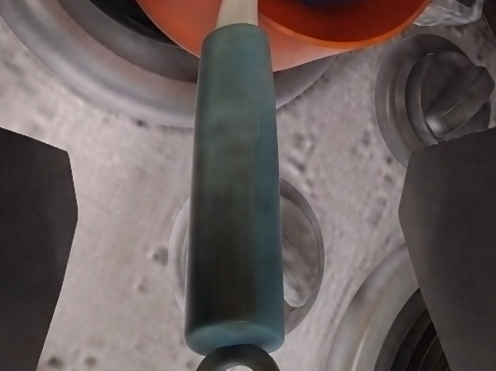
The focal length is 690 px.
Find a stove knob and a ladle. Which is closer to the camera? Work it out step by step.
Stove knob: pixel (431, 109), depth ≈ 24.2 cm
Ladle: pixel (233, 308), depth ≈ 9.1 cm
Comparison: 9.1 < 24.2
Closer to the camera: ladle
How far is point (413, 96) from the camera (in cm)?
24.3
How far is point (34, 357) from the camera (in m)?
0.078
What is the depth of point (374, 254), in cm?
24.0
